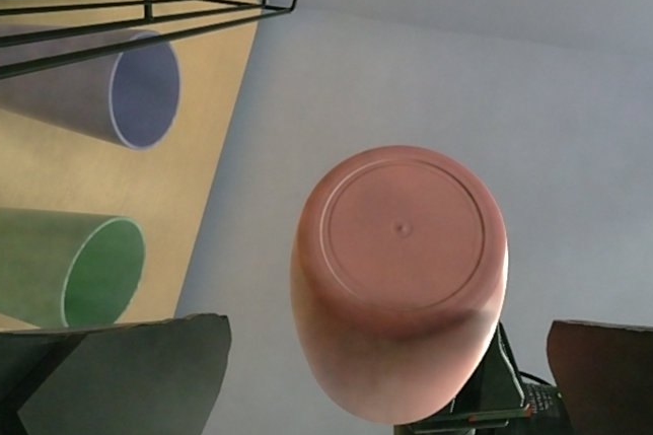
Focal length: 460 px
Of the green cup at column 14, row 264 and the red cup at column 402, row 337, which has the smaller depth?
red cup

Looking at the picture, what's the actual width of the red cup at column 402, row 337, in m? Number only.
0.06

